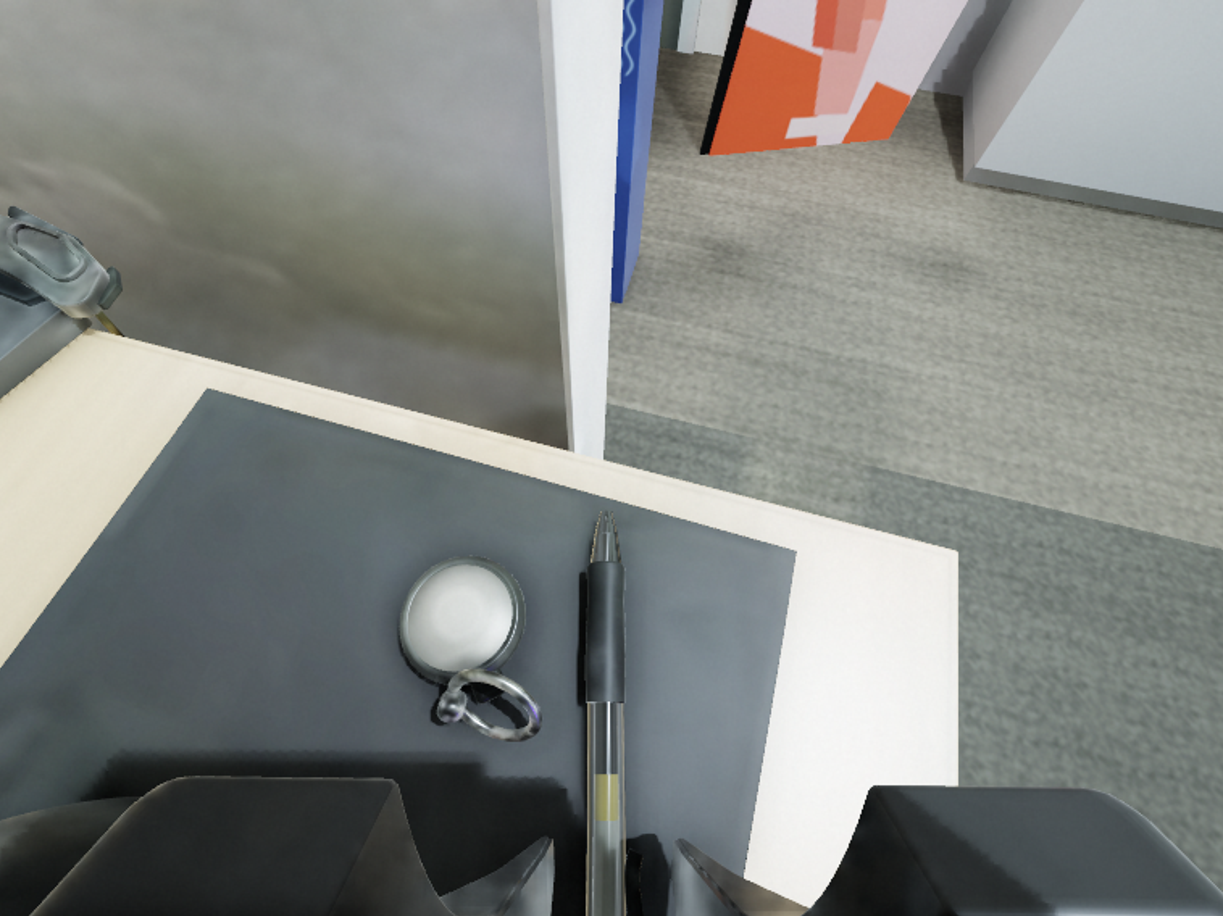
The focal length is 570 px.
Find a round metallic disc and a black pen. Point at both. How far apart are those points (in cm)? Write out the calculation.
Round metallic disc: at (442, 613), depth ~ 16.1 cm
Black pen: at (607, 682), depth ~ 15.2 cm
Gap in the image plane ~ 4.9 cm
Depth gap = 16.1 - 15.2 = 0.9 cm
Distance = sqrt(gap in the image plane**2 + depth gap**2) = sqrt(4.9**2 + 0.9**2) = 5.0 cm
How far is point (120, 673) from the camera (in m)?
0.163
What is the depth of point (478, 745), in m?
0.156
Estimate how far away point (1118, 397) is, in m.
1.134
